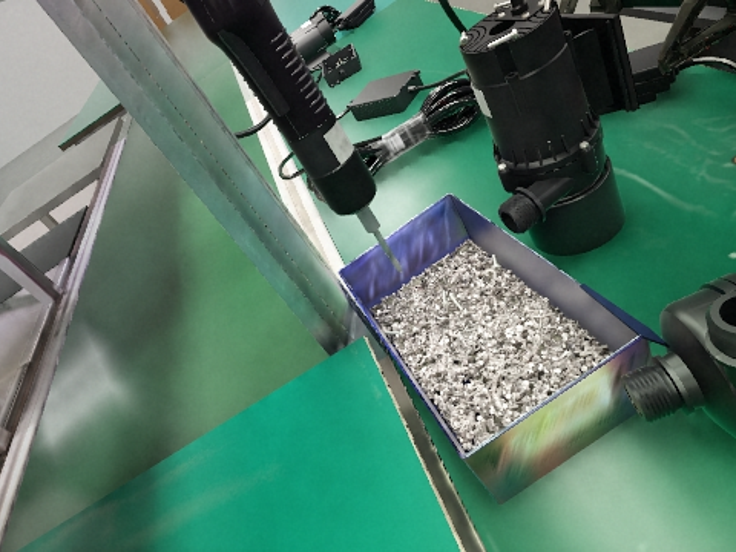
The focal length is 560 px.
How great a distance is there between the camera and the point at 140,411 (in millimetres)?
596

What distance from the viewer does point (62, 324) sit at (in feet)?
2.87

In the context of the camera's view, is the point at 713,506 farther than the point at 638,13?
No

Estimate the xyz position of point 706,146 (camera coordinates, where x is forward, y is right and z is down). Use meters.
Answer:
(0.470, 0.273, -0.105)

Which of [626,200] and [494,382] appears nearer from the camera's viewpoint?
[494,382]

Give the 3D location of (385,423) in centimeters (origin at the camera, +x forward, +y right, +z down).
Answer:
(37.6, 1.1, 10.0)

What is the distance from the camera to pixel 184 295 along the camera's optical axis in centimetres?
74.3

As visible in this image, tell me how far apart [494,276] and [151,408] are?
389mm

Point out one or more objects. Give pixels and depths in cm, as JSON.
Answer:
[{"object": "black pump", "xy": [548, 75], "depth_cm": 36.5}, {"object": "black cord coil", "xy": [445, 123], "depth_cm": 68.6}, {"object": "blue tray", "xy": [519, 453], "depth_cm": 31.7}]

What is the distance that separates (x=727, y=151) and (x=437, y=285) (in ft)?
0.81

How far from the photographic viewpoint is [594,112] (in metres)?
0.40

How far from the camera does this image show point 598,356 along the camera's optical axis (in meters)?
0.36

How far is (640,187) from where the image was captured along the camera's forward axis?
0.47 metres

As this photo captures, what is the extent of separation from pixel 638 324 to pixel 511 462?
0.336ft

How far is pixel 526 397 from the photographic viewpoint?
0.36 meters

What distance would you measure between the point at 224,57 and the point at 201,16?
172.3 cm

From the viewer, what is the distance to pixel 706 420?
31.9 cm

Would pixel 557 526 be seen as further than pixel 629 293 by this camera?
No
